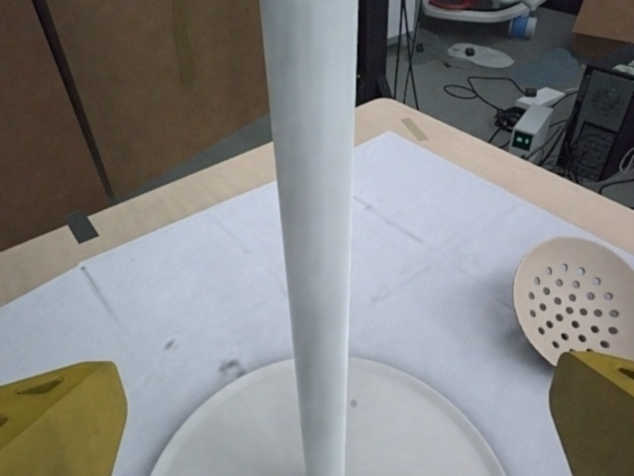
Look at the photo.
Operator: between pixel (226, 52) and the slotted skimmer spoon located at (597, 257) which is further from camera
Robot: pixel (226, 52)
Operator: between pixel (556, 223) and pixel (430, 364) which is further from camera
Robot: pixel (556, 223)
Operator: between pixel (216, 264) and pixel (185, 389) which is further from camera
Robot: pixel (216, 264)
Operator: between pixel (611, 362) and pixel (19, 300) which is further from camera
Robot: pixel (19, 300)
